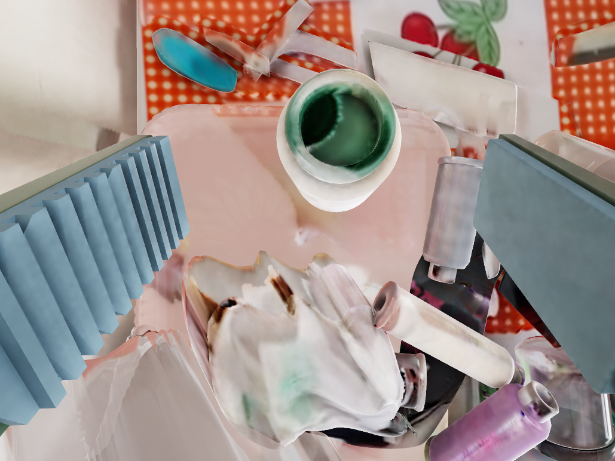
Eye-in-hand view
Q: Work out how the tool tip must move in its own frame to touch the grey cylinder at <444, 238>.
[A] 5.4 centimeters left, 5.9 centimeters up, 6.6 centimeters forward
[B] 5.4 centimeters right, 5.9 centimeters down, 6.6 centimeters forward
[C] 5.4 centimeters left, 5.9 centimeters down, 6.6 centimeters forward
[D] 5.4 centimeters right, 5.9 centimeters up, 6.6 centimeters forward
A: [B] 5.4 centimeters right, 5.9 centimeters down, 6.6 centimeters forward
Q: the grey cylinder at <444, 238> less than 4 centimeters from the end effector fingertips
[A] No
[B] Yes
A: [A] No
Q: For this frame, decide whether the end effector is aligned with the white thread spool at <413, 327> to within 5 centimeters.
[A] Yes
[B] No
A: [B] No
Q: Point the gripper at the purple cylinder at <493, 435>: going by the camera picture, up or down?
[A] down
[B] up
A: [A] down
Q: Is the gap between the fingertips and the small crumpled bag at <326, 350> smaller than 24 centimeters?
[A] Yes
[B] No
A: [A] Yes
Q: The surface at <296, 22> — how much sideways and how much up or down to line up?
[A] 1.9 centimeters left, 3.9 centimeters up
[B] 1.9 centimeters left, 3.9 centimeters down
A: [A] 1.9 centimeters left, 3.9 centimeters up
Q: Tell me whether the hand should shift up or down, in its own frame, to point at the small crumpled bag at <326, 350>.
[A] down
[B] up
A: [A] down
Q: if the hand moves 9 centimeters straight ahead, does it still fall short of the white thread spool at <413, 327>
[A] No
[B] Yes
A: [A] No
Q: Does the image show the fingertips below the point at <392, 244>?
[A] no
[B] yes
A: [A] no
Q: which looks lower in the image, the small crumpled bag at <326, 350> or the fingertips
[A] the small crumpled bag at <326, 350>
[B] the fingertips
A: [A] the small crumpled bag at <326, 350>
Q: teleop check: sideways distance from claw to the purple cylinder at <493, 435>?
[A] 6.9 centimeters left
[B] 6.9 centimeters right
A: [B] 6.9 centimeters right
